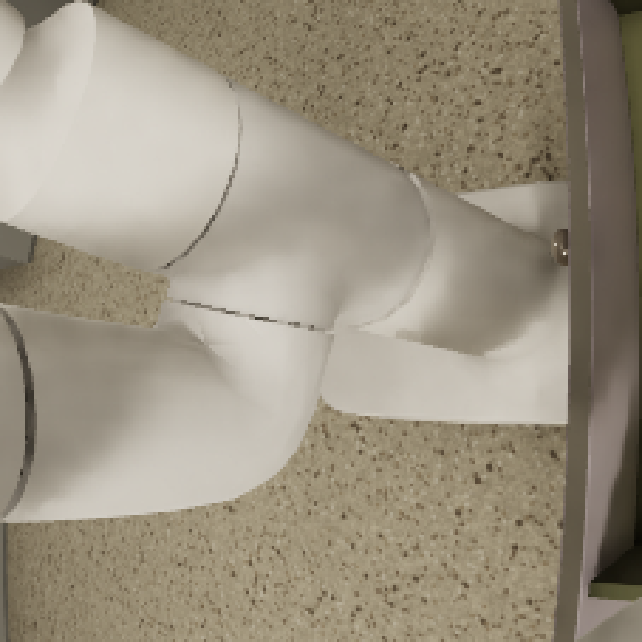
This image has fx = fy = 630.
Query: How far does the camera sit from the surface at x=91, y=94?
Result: ~28.0 cm.
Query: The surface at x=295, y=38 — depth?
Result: ~174.3 cm.
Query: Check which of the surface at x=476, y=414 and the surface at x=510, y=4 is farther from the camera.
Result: The surface at x=510, y=4.
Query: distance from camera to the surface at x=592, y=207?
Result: ~37.5 cm.
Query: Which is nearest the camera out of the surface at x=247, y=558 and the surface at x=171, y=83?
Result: The surface at x=171, y=83.
